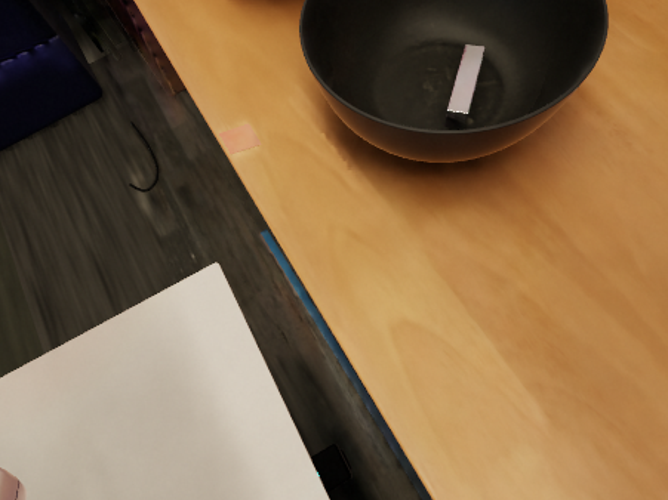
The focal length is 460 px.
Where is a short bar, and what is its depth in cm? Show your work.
Location: (468, 83)
Edges: (453, 128), (475, 45)
Span in pixels = sqrt((475 - 453)^2 + (128 - 45)^2) = 86 px
True span: about 6.0 cm
Depth = focal length * true span / span in pixels = 460 * 6.0 / 86 = 32.1 cm
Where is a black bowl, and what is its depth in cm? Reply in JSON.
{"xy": [372, 48], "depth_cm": 33.1}
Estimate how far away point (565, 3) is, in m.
0.281
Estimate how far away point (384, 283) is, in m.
0.269
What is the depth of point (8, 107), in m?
1.222
